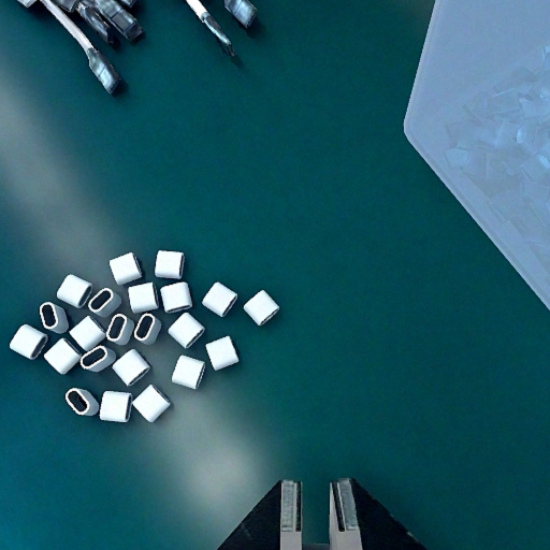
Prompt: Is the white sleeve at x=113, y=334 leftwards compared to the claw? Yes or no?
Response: Yes

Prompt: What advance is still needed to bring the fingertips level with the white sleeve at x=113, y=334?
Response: 2.6 in along the approach axis.

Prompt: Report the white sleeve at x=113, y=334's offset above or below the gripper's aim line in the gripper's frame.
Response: Nudge it 1.3 in up.

